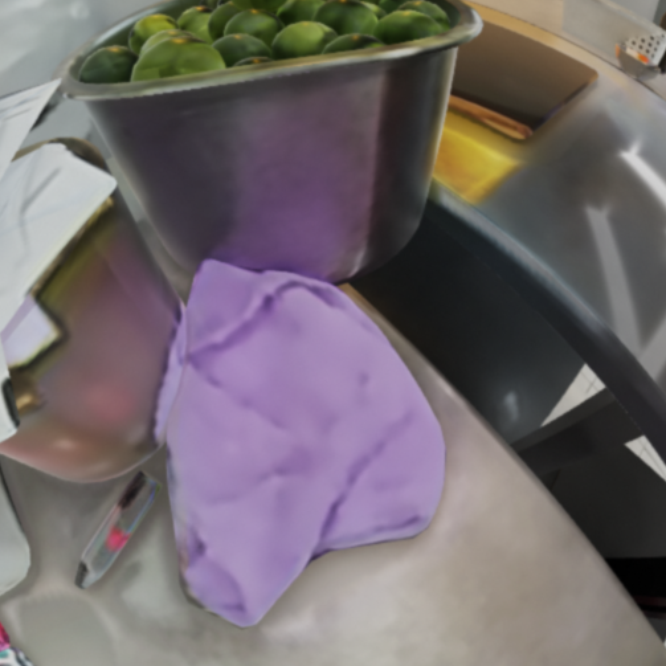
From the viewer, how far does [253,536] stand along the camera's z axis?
125mm

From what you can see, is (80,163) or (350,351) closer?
(80,163)

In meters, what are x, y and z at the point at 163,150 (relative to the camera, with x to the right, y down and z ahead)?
(-0.058, -0.066, 0.115)

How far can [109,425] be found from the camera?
116 millimetres

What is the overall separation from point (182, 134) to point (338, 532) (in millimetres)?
153

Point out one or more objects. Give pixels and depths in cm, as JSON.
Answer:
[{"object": "white basket", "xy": [571, 28], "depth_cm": 49.4}, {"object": "purple cloth", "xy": [297, 477], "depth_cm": 13.5}]

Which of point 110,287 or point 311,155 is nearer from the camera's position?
point 110,287

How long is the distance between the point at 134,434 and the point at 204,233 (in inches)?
3.57

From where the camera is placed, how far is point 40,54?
0.110 meters

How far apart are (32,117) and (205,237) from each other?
0.317 feet

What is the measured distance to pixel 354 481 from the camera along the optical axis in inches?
5.32

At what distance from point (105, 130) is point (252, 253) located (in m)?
0.085

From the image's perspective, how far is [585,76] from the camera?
356mm

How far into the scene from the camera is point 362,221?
0.161 m

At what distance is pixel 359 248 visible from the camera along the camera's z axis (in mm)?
178

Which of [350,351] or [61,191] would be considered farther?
[350,351]

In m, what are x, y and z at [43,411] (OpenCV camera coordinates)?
(-0.082, 0.023, 0.085)

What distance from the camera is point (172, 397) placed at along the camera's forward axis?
0.485ft
